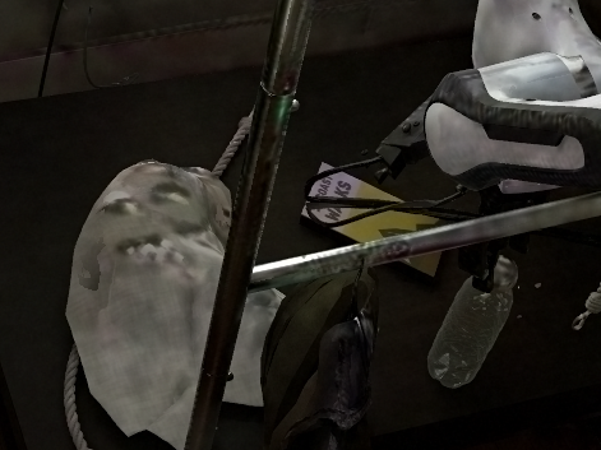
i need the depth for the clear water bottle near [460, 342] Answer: 1.58 m
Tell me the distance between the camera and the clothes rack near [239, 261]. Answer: 1.15 m
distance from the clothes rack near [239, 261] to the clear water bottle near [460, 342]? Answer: 0.49 m
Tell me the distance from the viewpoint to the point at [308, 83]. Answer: 1.92 m
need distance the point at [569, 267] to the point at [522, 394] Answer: 0.21 m
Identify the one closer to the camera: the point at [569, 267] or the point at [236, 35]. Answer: The point at [569, 267]
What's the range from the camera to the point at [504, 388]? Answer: 1.67 m
